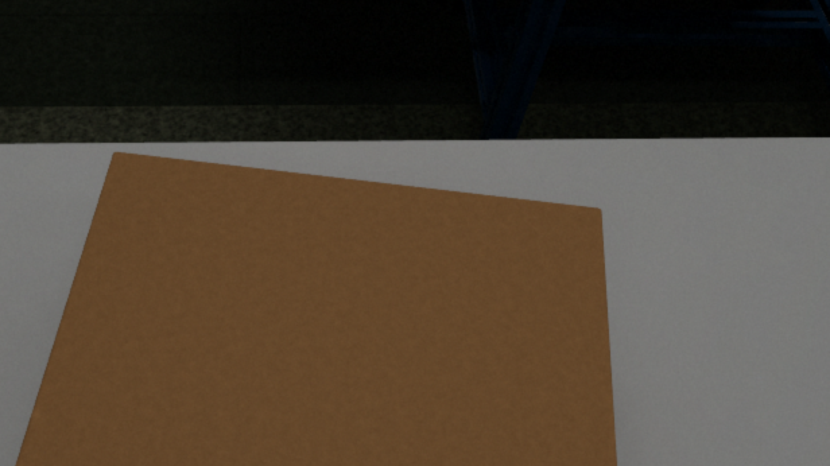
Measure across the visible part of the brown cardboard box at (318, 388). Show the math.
Actual size ≈ 25.9 cm
Edge pixels: (50, 353), (614, 428)
Size in the image = √((614 - 50)² + (428 - 353)²) = 569 px
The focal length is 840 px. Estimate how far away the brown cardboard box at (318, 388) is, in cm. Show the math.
Distance from the camera = focal length · actual size / size in the image = 840 · 25.9 / 569 = 38.2 cm
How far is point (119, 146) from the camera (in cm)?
56.6
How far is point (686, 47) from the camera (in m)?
1.654
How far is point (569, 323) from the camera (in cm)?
40.5
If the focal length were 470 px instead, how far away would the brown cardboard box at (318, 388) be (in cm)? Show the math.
Distance from the camera = focal length · actual size / size in the image = 470 · 25.9 / 569 = 21.4 cm
